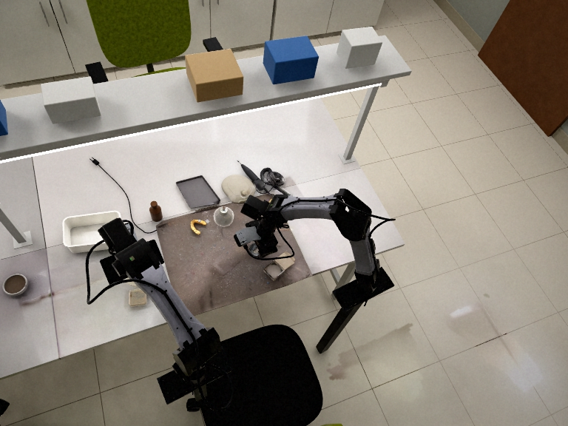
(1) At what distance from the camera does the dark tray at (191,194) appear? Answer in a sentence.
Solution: Measured from the camera, the dark tray at (191,194) is 1.67m away.
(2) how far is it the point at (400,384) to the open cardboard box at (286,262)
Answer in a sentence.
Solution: The distance separating the point at (400,384) and the open cardboard box at (286,262) is roughly 1.05m.
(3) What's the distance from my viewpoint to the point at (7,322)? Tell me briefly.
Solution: The point at (7,322) appears at a camera distance of 1.36m.
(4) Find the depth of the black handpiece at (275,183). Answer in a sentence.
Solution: The distance from the camera to the black handpiece at (275,183) comes out to 1.73m.
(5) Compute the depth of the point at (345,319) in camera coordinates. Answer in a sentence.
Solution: The camera sees the point at (345,319) at a depth of 1.74m.
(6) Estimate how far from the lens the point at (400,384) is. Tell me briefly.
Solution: The depth at the point at (400,384) is 2.16m.
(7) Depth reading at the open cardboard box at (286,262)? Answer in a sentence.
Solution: The distance from the camera to the open cardboard box at (286,262) is 1.56m.
